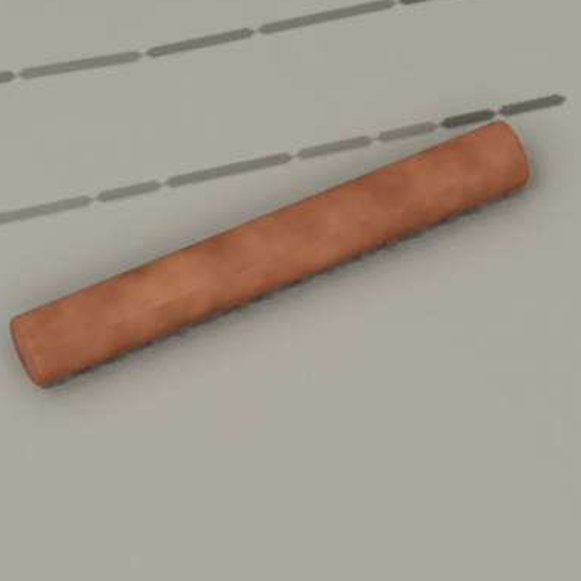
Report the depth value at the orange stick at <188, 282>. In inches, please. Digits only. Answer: 19.6
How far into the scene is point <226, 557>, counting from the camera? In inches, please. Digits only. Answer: 18.9
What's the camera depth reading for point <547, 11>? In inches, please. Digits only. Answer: 21.3
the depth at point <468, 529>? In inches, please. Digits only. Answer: 19.1
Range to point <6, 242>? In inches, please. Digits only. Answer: 20.2
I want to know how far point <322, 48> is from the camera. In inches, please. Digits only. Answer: 21.1
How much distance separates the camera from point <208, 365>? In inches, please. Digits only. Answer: 19.7
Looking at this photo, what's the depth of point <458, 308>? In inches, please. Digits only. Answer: 20.0
